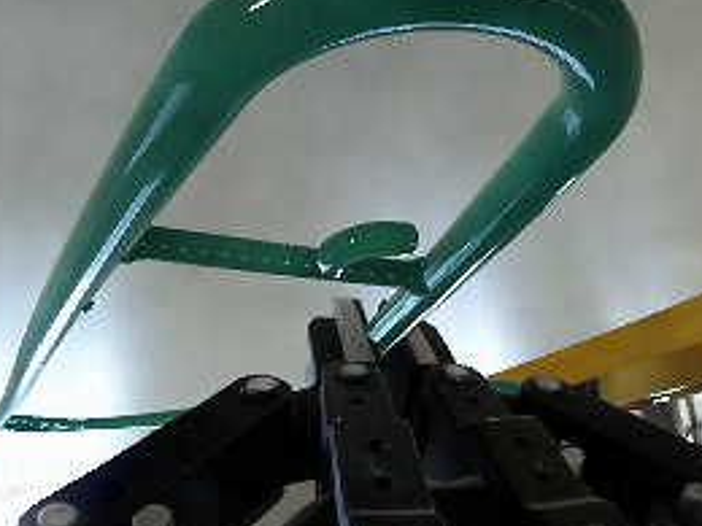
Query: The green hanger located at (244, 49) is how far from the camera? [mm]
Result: 43
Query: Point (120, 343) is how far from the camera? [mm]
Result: 341
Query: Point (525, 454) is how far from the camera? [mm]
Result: 96
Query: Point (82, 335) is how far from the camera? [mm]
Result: 316
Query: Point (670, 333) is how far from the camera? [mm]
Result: 736
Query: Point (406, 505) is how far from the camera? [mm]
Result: 81
